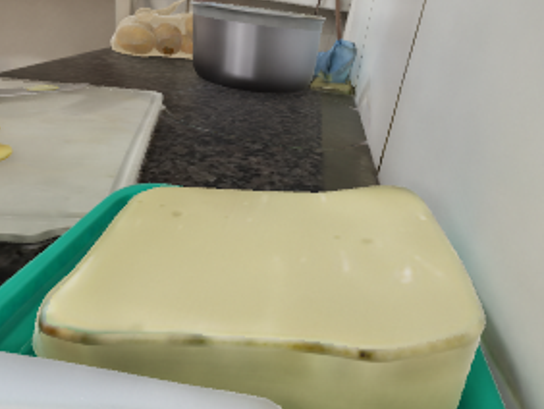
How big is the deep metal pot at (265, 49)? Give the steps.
Real span ≈ 22.2 cm
Edges: (193, 42), (316, 57)
Apparent span = √((316 - 193)² + (57 - 42)²) = 124 px
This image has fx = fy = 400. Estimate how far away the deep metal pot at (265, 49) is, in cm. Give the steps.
Distance from the camera = focal length × real span / apparent span = 400 × 22.2 / 124 = 71.6 cm
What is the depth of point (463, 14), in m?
0.27
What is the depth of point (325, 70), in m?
0.85
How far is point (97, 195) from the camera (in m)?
0.31
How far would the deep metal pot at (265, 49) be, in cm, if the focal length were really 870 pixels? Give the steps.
Distance from the camera = focal length × real span / apparent span = 870 × 22.2 / 124 = 155.8 cm
